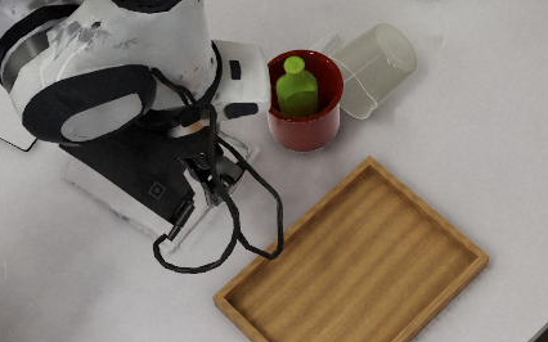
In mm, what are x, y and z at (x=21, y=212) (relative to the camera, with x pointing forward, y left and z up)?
(1234, 279, -46)

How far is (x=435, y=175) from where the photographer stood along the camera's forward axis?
3.986 ft

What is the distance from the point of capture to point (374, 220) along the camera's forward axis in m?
1.187

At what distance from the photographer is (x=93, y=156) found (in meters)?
1.009

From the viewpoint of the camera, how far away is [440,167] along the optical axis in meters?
1.219

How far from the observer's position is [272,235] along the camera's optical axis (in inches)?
47.10

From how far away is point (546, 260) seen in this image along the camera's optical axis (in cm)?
115.8

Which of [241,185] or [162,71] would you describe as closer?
[162,71]

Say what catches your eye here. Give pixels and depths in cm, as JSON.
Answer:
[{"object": "green bottle", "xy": [291, 90], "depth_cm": 117.3}, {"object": "wooden tray", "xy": [241, 325], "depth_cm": 112.4}, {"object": "clear cup", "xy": [386, 59], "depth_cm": 120.9}]

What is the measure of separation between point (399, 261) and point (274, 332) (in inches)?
5.89

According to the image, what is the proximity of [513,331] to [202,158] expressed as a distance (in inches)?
14.13

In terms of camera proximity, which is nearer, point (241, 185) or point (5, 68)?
point (5, 68)

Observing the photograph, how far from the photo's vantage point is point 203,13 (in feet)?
2.990

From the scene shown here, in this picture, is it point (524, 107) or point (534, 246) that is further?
point (524, 107)

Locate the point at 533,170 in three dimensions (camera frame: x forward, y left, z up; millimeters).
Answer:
(1208, -280, 1)

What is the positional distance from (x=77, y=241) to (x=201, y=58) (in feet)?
1.179

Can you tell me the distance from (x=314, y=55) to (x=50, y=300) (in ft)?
1.255

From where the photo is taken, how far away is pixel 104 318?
1167 mm
